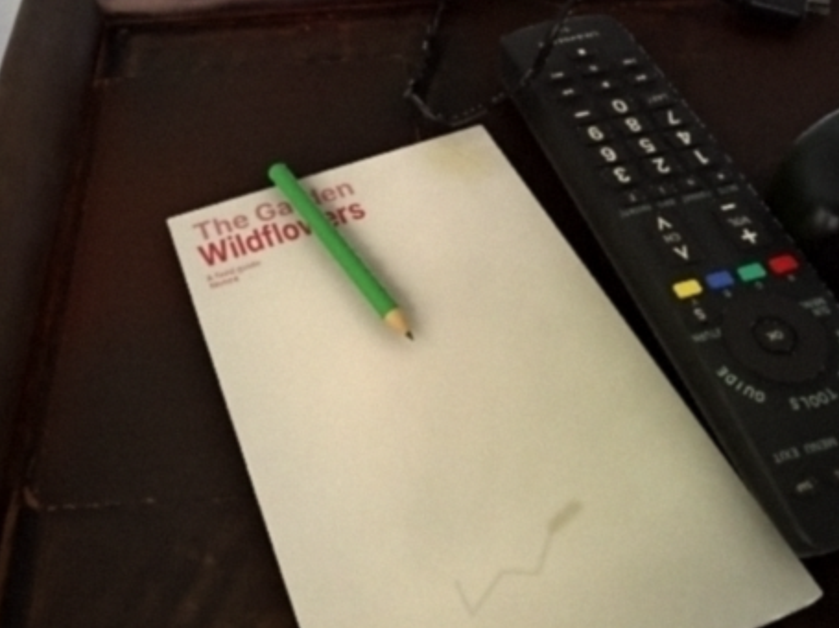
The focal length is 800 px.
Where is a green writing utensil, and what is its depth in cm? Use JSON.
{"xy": [395, 312], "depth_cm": 24.4}
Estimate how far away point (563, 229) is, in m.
0.28
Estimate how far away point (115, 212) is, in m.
0.29
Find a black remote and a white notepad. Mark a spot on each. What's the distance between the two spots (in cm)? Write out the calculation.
Black remote: pixel (836, 422), depth ≈ 21.3 cm
White notepad: pixel (428, 483), depth ≈ 21.7 cm
Gap across the image ≈ 11.0 cm
Depth gap = 21.7 - 21.3 = 0.4 cm
Distance = sqrt(gap across the image^2 + depth gap^2) = sqrt(11.0^2 + 0.4^2) = 11.0 cm
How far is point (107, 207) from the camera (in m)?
0.29
